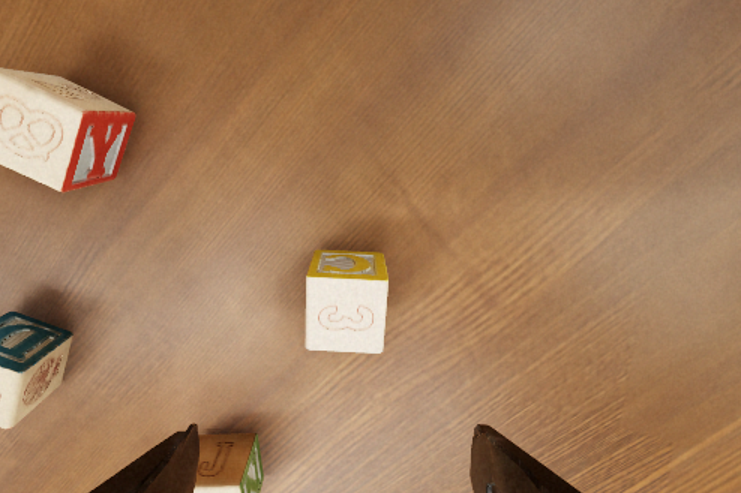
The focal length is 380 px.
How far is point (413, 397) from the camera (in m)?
0.184
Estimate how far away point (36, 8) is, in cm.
14.1
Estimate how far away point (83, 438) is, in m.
0.195
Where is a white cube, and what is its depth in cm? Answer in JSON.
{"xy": [350, 301], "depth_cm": 13.8}
